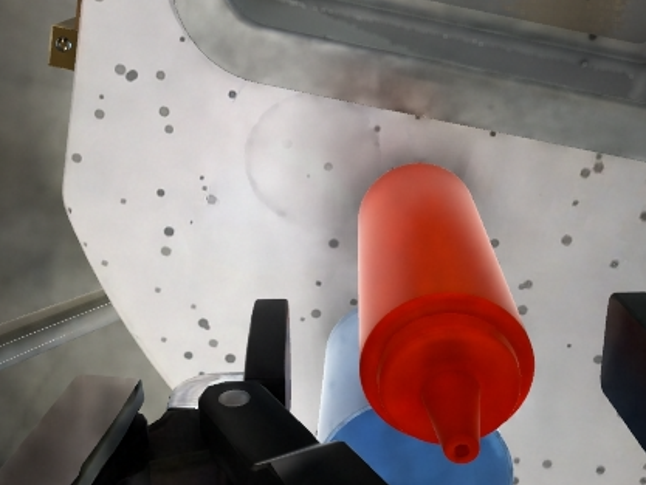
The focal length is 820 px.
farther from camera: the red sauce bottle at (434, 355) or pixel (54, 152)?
pixel (54, 152)

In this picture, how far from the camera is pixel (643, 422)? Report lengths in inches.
5.8

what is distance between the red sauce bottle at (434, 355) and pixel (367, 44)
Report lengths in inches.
4.1

